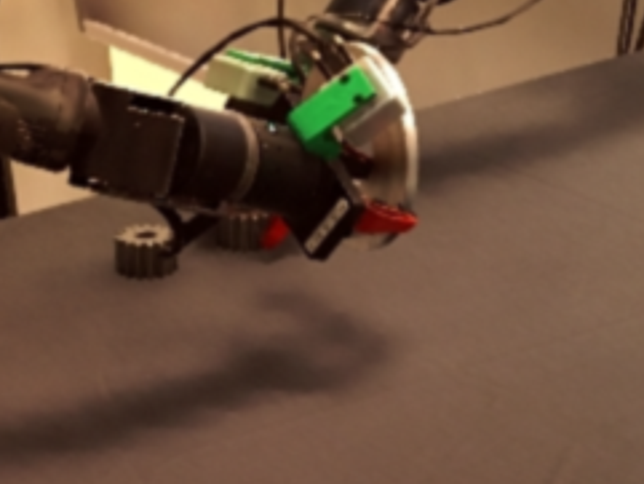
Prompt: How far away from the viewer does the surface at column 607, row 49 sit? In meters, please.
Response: 5.35

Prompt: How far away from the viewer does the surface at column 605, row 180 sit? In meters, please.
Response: 4.08

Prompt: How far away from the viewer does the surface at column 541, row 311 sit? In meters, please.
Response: 3.84

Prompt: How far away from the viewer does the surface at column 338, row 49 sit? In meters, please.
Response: 3.71

